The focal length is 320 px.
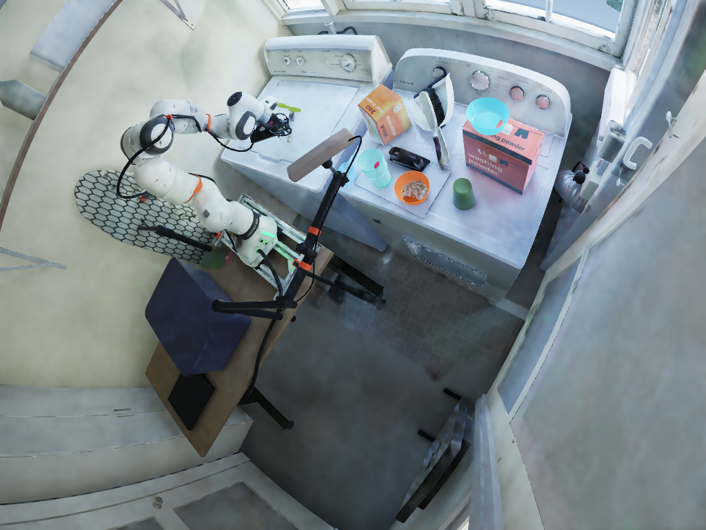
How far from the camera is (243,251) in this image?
1246 millimetres

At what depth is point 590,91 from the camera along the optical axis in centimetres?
91.6

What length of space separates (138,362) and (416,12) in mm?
2358

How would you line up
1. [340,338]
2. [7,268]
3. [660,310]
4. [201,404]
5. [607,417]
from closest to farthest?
[660,310]
[607,417]
[7,268]
[201,404]
[340,338]

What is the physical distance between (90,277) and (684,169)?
1999mm

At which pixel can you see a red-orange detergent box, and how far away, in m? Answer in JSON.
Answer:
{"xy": [518, 139], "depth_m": 0.743}

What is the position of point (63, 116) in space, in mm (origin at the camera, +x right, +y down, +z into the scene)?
(-1140, -584, 797)

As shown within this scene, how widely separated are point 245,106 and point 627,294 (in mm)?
1218

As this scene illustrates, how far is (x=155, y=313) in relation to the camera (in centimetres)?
123.4

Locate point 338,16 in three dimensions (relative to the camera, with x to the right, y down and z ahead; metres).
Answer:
(-0.068, -1.198, 1.224)

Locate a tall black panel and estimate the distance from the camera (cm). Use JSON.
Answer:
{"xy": [460, 433], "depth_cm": 99.7}

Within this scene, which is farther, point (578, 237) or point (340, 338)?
point (340, 338)

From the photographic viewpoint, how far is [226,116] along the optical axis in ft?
3.441

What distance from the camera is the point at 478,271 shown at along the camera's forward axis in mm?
1259

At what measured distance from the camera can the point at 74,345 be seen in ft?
3.864

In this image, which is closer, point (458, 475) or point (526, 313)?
point (458, 475)

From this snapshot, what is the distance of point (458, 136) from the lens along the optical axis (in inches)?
41.22

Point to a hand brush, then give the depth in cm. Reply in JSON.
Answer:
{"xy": [427, 96], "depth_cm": 99.0}

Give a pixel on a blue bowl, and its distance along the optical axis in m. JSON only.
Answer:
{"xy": [483, 111], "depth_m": 0.796}

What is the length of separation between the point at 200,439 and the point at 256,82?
1872 mm

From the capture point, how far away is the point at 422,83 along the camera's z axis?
1.096 m
